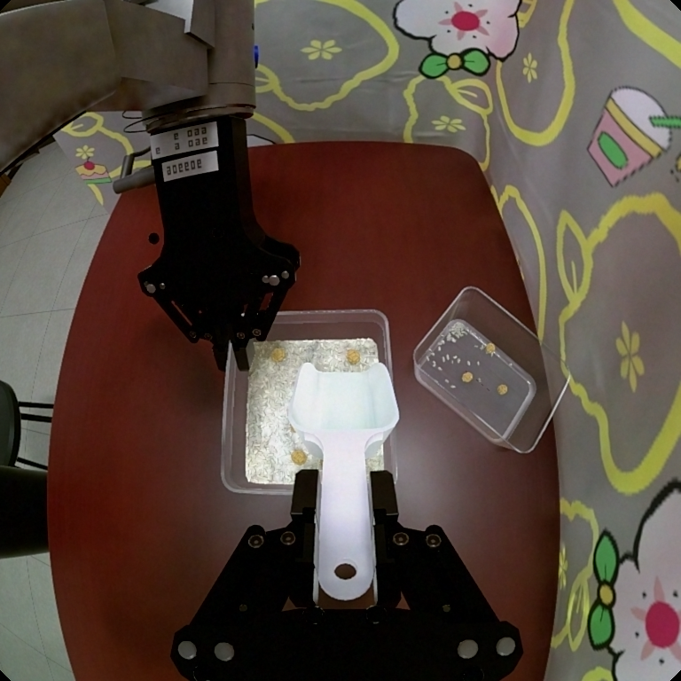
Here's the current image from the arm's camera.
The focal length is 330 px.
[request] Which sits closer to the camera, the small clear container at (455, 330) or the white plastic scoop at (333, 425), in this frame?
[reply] The white plastic scoop.
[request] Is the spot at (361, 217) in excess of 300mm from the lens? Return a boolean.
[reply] True
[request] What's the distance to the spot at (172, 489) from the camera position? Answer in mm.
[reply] ~274mm.
